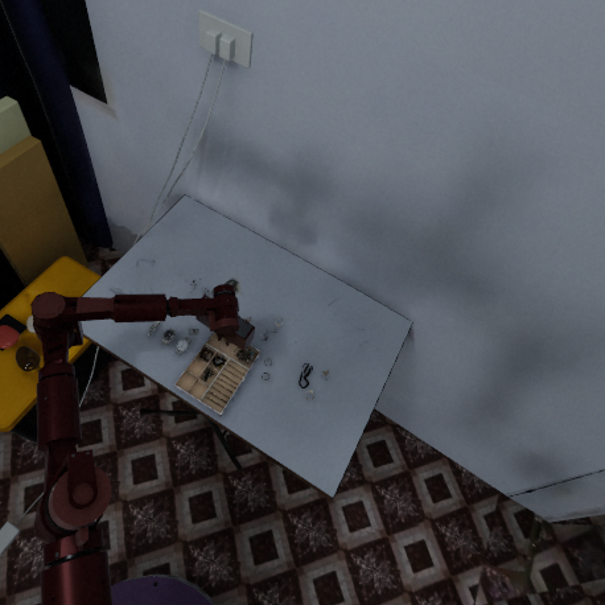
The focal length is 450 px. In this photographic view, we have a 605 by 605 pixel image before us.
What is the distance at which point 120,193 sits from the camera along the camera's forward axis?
1834 millimetres

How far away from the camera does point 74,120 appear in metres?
1.546

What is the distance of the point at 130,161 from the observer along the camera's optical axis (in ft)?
5.328

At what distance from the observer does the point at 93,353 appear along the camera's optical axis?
1.789m

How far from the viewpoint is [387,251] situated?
131.9 cm

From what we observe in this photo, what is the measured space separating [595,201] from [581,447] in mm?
948

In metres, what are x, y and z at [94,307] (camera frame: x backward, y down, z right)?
(-0.897, 0.007, -0.427)

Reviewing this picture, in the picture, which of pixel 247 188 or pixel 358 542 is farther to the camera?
pixel 358 542

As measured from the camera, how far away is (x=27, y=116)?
164.8cm

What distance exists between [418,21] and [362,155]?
339 millimetres

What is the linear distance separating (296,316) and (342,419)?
339 mm

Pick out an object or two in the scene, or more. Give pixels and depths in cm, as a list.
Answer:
- jewelry tray (188, 386): 125.3 cm

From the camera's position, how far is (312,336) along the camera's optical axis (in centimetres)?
140.3

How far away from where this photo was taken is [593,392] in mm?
1312

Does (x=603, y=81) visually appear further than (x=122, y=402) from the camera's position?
No

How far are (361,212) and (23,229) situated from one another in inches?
52.24

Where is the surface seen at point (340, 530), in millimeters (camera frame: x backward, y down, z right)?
(-1861, 887, 142)

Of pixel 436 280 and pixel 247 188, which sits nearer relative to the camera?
pixel 436 280
